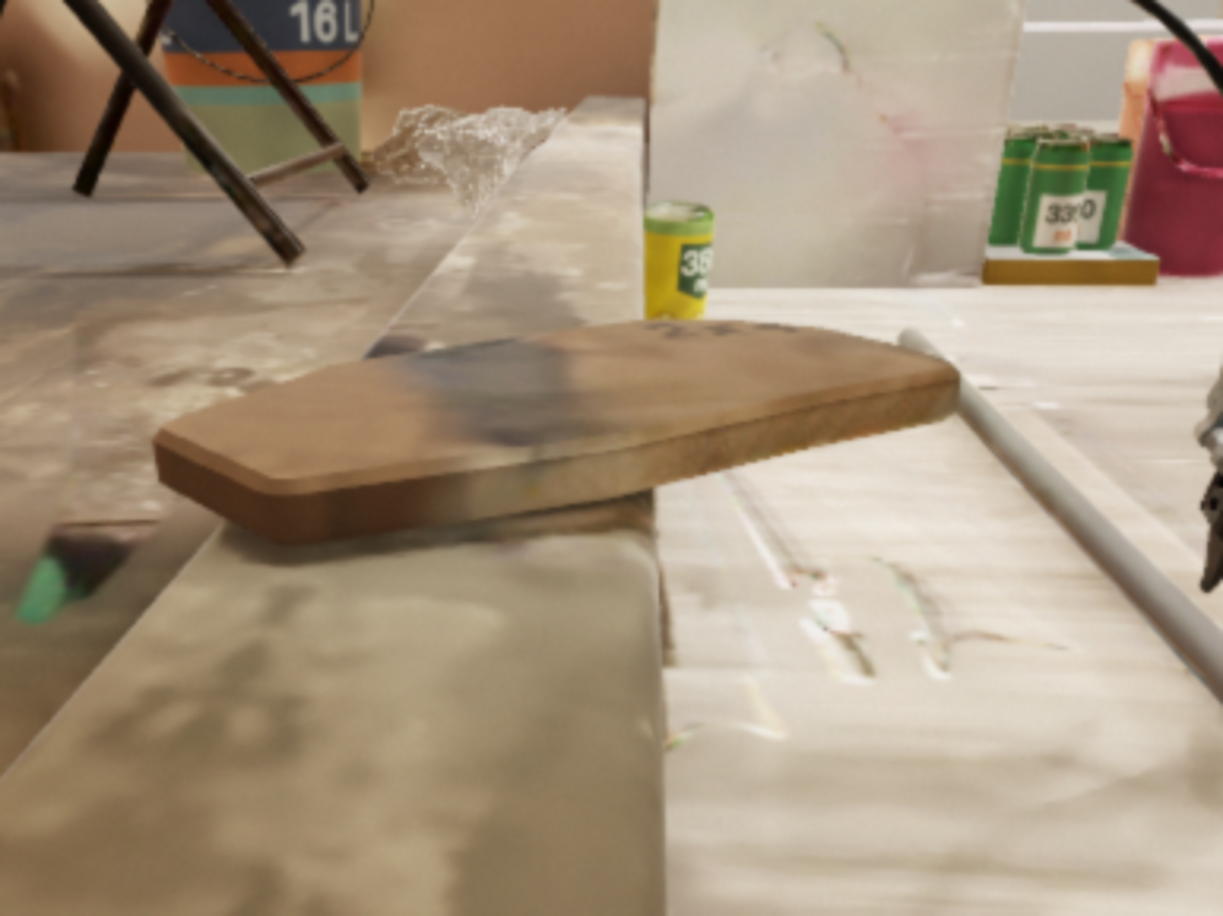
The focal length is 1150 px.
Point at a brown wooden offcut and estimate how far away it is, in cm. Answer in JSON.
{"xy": [365, 419], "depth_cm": 25.5}
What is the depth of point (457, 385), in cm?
27.9
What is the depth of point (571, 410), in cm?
26.0
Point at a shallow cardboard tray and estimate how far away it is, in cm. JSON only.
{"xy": [1050, 270], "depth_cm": 125.0}
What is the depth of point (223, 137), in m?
1.517
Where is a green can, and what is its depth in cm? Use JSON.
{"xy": [1053, 156], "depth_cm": 121.5}
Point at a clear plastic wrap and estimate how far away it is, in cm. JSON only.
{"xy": [426, 141], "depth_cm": 116.3}
